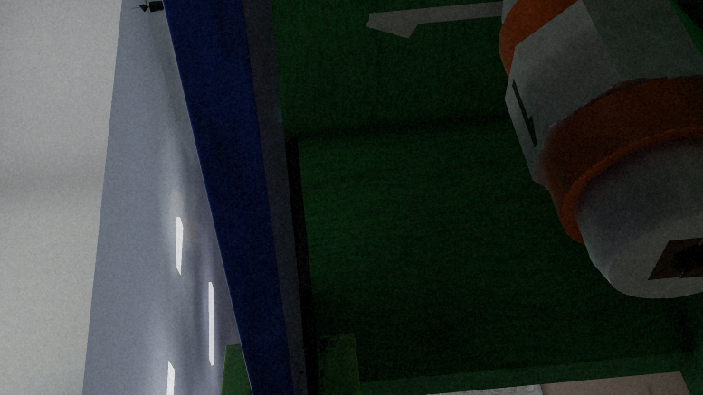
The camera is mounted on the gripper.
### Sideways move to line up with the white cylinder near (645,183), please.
10.4 centimeters to the right.

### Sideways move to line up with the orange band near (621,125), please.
10.0 centimeters to the right.

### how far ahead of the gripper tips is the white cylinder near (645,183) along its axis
7.1 centimeters.

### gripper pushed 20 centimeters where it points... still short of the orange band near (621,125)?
Nope.

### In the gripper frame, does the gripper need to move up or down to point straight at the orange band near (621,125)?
Up.

